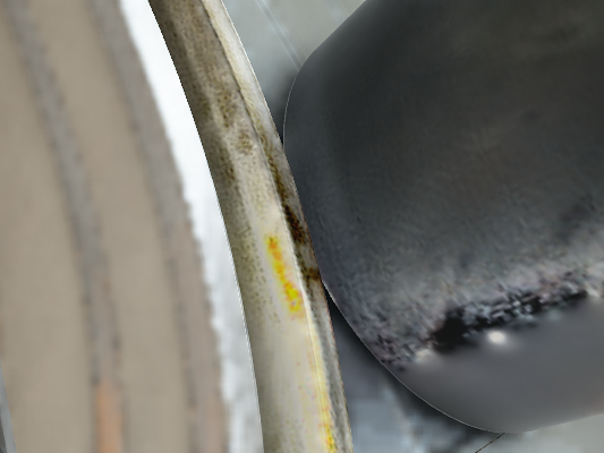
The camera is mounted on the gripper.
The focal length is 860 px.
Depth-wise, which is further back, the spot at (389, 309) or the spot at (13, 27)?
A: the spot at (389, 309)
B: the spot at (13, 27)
A

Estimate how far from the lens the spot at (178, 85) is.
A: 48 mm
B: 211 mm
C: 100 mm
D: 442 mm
B

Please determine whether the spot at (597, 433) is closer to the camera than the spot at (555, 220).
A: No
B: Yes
A

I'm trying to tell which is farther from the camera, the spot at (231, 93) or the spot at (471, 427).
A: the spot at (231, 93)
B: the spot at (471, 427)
B

